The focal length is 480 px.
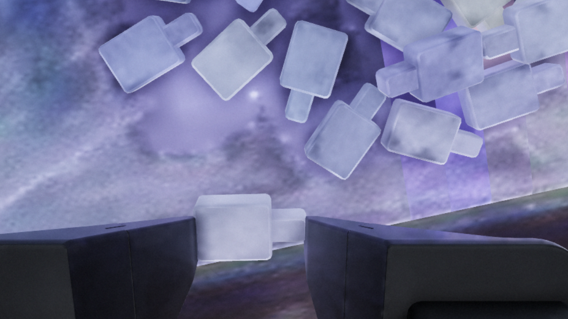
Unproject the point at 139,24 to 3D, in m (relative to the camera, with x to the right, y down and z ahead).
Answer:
(-0.045, -0.043, 0.150)

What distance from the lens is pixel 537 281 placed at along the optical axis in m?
0.070

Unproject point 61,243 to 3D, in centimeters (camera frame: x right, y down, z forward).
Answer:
(-3.2, 1.2, 6.8)

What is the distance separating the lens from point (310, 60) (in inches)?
6.05

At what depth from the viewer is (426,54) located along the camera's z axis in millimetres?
143

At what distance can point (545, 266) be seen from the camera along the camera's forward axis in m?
0.070

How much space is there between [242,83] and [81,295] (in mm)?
95

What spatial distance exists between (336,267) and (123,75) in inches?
3.82

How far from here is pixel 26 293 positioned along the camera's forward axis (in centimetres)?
7.0

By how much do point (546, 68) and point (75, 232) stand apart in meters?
0.149

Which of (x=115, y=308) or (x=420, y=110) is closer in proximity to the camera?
(x=115, y=308)

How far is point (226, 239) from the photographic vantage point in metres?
0.135

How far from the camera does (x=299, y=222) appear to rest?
136mm

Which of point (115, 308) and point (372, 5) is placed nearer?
point (115, 308)

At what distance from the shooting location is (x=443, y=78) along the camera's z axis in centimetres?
14.8

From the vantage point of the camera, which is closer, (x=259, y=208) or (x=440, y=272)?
(x=440, y=272)

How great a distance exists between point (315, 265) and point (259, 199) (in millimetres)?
28
